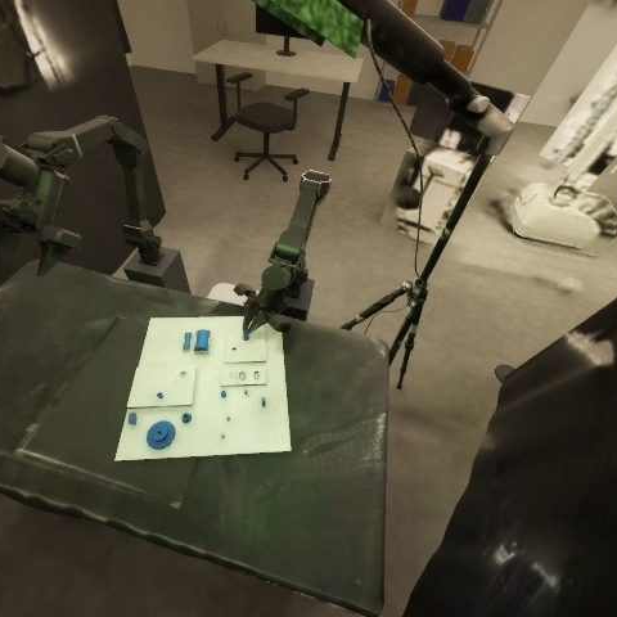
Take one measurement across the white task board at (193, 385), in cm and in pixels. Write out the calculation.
Real size ≈ 38.1 cm
Edges: (131, 389), (285, 381)
Apparent size = √((285 - 131)² + (389 - 381)²) = 154 px
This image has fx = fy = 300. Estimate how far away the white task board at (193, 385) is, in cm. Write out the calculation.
Depth = focal length × real size / apparent size = 300 × 38.1 / 154 = 74.2 cm
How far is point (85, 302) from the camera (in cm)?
92.2
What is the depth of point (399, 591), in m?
1.105
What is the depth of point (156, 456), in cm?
66.2
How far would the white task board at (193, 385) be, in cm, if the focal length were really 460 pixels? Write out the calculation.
Depth = focal length × real size / apparent size = 460 × 38.1 / 154 = 113.8 cm
